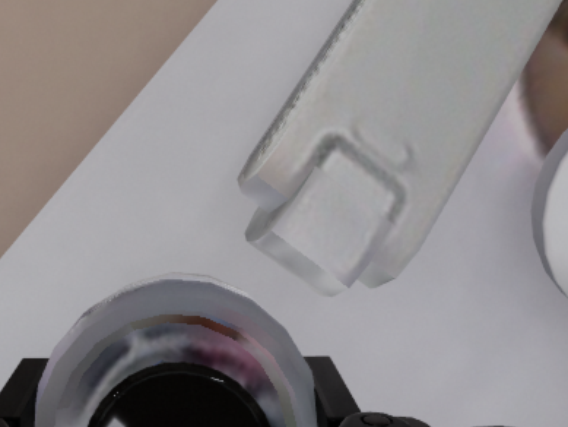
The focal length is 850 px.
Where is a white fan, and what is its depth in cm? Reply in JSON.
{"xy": [359, 148], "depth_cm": 17.5}
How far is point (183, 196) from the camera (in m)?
0.22
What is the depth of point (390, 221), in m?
0.17
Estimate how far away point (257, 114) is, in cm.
22.1
